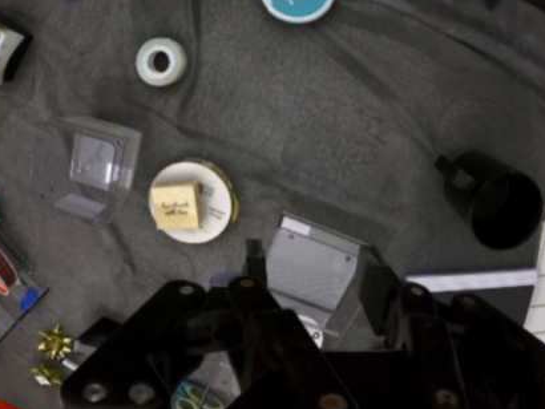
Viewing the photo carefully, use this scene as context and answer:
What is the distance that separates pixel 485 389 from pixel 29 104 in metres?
0.549

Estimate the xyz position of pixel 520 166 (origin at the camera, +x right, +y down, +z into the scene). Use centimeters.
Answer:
(30.1, -5.2, 42.8)

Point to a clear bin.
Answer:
(65,171)

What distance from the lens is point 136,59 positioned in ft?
1.392

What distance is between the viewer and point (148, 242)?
1.666 ft

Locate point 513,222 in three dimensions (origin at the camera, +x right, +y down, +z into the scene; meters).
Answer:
(0.259, 0.013, 0.381)

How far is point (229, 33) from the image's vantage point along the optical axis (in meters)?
0.409

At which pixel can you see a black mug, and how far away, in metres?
(468, 182), 0.351 metres

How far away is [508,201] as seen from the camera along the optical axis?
40.3 cm

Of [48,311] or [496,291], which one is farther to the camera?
[48,311]

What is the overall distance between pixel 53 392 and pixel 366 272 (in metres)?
0.751

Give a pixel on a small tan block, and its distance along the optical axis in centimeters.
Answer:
[168,207], 43.6 centimeters

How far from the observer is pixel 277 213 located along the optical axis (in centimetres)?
47.6

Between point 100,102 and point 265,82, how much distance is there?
0.196 metres

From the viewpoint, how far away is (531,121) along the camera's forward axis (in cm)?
40.8

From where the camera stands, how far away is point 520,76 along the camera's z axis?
0.389 m

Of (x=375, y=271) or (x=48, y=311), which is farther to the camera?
(x=48, y=311)

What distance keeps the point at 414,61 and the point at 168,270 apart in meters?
0.397

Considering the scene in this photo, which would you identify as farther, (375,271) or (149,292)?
(149,292)

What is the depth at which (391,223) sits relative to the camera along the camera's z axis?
46.8 centimetres
